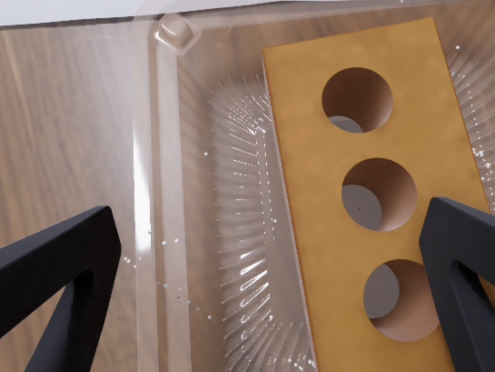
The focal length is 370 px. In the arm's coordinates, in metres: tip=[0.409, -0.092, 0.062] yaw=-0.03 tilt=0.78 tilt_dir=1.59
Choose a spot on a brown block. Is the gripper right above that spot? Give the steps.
Brown block: at (316, 159)
Going straight down, the gripper lands at: (273, 237)
Offset right in the image ≈ 0.013 m
Offset up in the image ≈ 0.019 m
Image right, in the arm's axes = (cos(yaw), sin(yaw)) = (cos(-0.03), sin(-0.03)) = (1.000, -0.030)
Image up, in the arm's axes = (-sin(yaw), cos(yaw)) = (0.030, 1.000)
Move = offset right * image right + offset up * image up = 0.013 * (1.000, -0.030) + 0.019 * (0.030, 1.000) = (0.014, 0.019) m
Target = tip + move = (0.409, -0.092) + (0.014, 0.019) = (0.423, -0.073) m
Distance to move = sqrt(0.014^2 + 0.019^2) = 0.024 m
Lined up (within 0.02 m)? 0.024 >= 0.02, so no
